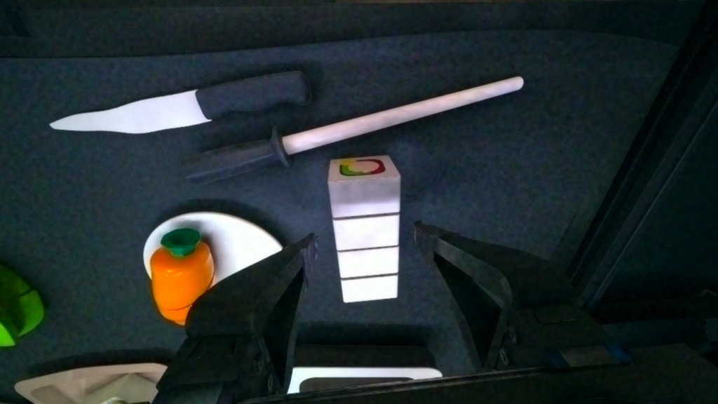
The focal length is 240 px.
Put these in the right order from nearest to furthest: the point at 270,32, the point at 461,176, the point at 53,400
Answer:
the point at 270,32, the point at 461,176, the point at 53,400

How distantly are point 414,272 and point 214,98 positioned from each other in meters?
0.183

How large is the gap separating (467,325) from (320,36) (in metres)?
0.153

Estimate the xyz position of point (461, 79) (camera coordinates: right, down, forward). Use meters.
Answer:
(0.058, -0.069, 0.133)

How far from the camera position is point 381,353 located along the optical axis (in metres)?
0.217

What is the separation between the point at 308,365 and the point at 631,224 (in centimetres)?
26.8

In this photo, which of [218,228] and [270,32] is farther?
[218,228]

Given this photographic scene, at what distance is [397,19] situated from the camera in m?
0.119

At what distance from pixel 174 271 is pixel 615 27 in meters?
0.281

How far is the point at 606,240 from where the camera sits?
0.178m

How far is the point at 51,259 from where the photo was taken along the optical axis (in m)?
0.170

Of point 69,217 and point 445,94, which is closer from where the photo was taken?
point 445,94

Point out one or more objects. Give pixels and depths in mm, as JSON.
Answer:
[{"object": "knife", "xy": [245, 92], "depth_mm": 118}, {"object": "white block", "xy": [377, 235], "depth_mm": 133}, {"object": "toy sharpening steel", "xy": [226, 156], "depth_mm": 124}, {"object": "green toy", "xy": [16, 310], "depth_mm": 171}]

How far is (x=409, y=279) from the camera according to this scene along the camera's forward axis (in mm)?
204

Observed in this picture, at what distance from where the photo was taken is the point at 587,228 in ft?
0.628

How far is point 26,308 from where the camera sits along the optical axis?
0.176 meters

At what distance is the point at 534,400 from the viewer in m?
0.052

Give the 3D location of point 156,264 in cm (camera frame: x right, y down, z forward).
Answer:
(-12.0, 3.7, 13.9)
